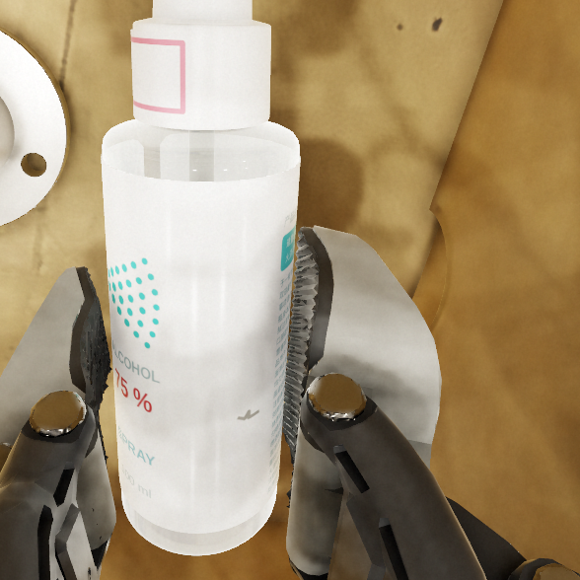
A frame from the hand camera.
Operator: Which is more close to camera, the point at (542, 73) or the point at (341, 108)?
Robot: the point at (542, 73)
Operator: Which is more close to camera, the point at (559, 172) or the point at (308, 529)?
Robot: the point at (308, 529)
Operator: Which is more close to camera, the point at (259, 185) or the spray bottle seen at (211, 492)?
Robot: the point at (259, 185)
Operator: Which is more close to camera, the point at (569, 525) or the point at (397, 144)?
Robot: the point at (569, 525)
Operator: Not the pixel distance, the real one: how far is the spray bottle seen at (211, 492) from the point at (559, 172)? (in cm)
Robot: 10.3 centimeters
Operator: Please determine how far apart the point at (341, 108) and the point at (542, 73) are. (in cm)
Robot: 5.0 centimeters
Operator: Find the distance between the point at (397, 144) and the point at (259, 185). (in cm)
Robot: 8.2 centimeters
